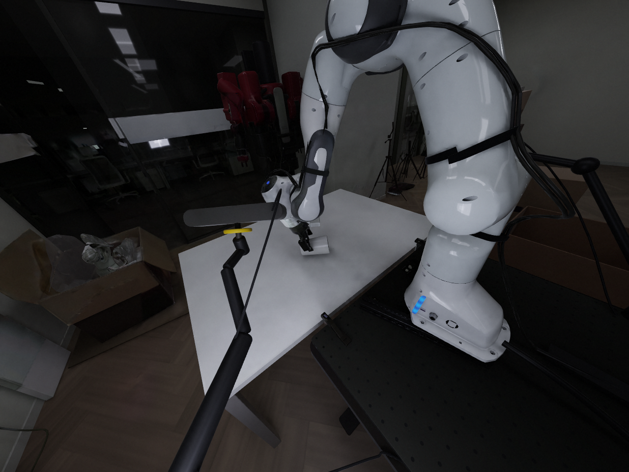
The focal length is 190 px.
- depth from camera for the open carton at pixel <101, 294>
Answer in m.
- 1.277 metres
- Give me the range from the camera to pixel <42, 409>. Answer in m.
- 1.108 metres
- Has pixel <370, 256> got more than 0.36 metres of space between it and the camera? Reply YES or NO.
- YES
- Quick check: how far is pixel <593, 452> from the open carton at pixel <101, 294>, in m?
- 2.153 metres
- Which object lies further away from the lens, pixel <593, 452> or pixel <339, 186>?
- Pixel <339, 186>
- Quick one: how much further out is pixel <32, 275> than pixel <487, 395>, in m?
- 0.804 metres
